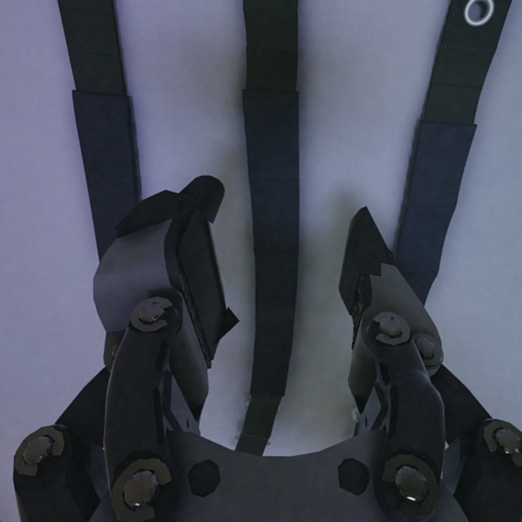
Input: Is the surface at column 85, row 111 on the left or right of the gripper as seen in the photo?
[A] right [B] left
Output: B
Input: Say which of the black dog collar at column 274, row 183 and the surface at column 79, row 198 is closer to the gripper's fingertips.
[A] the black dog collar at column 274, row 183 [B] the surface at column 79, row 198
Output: A
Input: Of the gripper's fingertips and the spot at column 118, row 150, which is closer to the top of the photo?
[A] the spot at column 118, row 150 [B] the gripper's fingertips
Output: A
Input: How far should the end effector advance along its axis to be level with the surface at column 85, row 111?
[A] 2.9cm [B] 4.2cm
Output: B
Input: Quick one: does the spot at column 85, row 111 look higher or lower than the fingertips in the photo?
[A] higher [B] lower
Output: A
